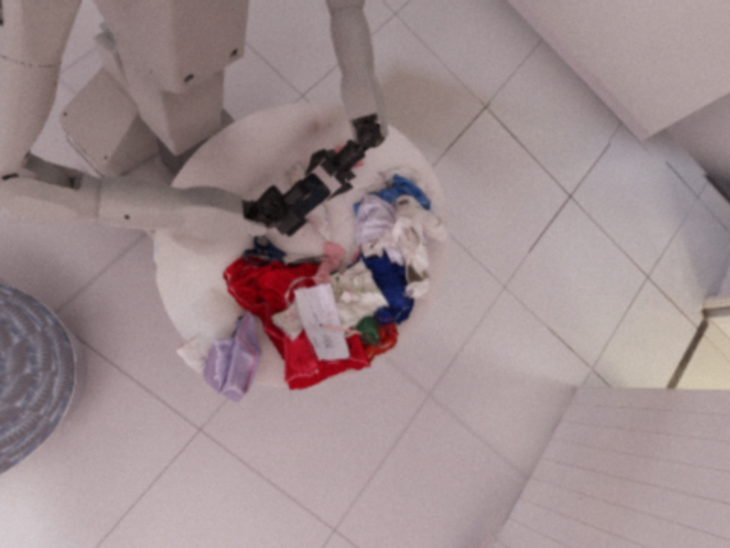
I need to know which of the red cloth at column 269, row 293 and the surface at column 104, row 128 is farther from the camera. surface at column 104, row 128
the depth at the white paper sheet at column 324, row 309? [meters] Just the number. 1.43
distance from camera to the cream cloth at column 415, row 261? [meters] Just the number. 1.49
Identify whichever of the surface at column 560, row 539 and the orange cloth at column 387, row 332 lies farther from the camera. surface at column 560, row 539
